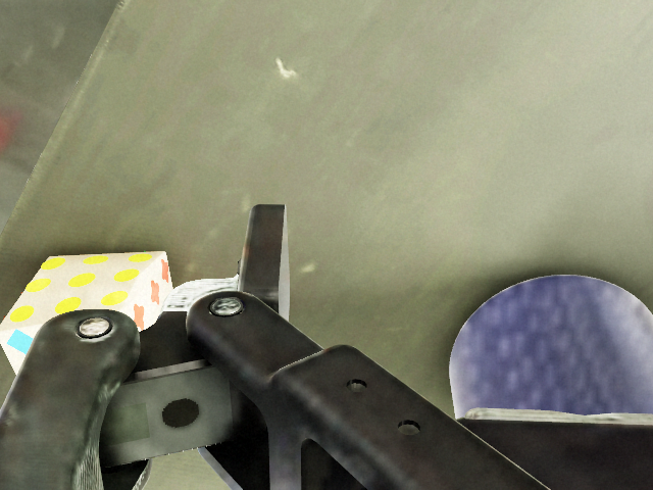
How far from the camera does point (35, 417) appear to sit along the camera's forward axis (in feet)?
0.305

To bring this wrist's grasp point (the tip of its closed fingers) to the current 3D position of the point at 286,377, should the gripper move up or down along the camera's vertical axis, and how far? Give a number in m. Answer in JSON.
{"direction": "down", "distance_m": 0.020}

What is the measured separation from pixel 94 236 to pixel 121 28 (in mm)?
88

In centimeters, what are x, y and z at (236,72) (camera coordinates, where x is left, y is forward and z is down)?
(3.3, 28.8, -6.3)

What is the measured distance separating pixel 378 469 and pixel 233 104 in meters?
0.229

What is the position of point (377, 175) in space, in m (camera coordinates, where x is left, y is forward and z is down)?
(-0.020, 0.305, -0.027)

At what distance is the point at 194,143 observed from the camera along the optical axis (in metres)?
0.302

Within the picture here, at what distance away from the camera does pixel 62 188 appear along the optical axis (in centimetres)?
31.3

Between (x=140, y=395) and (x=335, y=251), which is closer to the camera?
(x=140, y=395)

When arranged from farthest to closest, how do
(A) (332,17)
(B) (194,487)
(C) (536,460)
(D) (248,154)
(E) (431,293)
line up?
(B) (194,487), (E) (431,293), (D) (248,154), (A) (332,17), (C) (536,460)

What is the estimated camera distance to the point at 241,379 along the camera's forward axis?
0.103 m

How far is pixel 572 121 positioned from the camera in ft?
0.956

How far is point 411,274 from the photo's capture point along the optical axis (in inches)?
12.79

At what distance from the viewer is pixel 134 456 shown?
116 mm

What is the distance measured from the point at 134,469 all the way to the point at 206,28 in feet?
0.650

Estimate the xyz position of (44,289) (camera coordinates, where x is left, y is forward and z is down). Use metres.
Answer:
(0.109, 0.302, 0.017)

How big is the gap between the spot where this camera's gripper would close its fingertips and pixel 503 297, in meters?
0.151

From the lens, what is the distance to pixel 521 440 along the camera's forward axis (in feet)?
0.312

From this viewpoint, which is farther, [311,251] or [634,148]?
[311,251]

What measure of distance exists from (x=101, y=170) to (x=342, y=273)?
4.15 inches

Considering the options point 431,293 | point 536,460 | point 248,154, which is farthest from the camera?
point 431,293

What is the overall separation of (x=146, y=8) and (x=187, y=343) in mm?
194

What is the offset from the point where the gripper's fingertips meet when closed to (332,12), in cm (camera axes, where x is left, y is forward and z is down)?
(3.3, 10.5, -7.8)

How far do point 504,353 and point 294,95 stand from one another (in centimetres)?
12.3

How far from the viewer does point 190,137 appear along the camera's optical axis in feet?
0.987

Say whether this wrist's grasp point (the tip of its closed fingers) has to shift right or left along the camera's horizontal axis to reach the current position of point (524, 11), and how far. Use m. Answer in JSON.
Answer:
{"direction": "right", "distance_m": 0.034}

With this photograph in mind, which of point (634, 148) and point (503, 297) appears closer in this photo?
point (634, 148)
